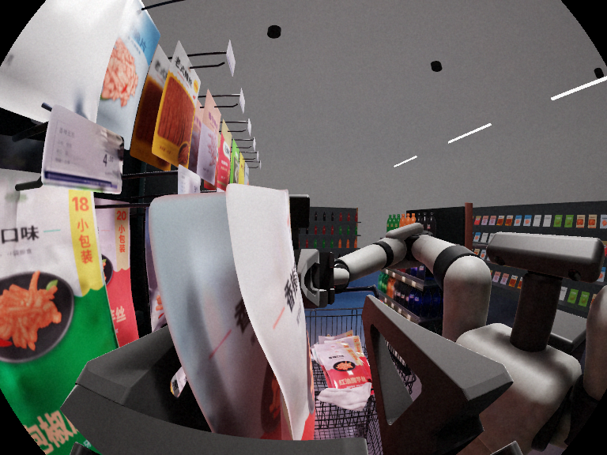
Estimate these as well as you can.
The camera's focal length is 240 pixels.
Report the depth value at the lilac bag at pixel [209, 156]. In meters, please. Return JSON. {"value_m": 0.552}
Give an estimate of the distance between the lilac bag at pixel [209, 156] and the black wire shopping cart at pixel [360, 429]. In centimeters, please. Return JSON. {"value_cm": 162.8}
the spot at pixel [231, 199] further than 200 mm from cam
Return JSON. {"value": false}
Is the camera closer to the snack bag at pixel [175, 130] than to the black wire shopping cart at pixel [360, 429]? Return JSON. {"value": true}
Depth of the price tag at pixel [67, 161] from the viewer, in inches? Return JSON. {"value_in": 3.1}
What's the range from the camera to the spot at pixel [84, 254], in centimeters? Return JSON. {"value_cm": 13.5}
